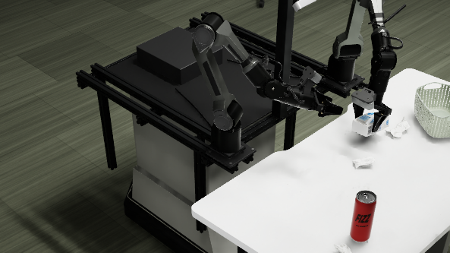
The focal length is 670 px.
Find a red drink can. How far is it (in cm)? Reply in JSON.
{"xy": [368, 203], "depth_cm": 177.8}
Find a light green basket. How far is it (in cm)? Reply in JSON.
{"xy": [435, 127], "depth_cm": 221.2}
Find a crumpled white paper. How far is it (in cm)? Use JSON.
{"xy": [344, 248], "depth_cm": 183.8}
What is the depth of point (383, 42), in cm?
207.6
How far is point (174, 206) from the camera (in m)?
2.83
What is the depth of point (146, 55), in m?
2.63
